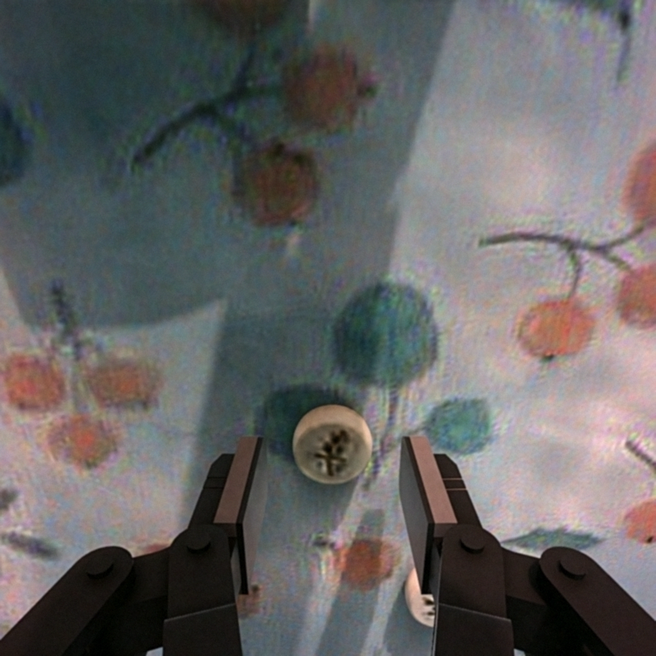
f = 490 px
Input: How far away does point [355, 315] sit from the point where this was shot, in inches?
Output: Roughly 5.7 inches from the viewpoint.
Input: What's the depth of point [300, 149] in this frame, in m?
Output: I'd say 0.128 meters.
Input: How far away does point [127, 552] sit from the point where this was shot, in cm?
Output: That's 10.2 centimeters.
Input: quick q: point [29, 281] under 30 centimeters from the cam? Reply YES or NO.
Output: YES
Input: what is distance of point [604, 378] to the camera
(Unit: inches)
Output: Approximately 6.0 inches.
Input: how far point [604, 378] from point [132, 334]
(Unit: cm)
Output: ~14.4 centimeters
